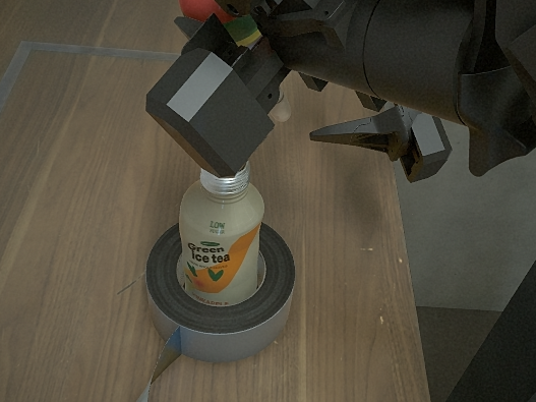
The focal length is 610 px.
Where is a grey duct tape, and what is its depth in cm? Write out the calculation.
Location: (231, 340)
Endpoints: (149, 308), (287, 317)
Span in the image = √((287 - 149)² + (317 - 308)²) = 138 px
Real span ≈ 12.0 cm
Depth = focal length × real span / span in the image = 610 × 12.0 / 138 = 53.0 cm
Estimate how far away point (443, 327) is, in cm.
161.7
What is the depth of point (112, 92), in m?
0.78
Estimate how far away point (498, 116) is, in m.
0.24
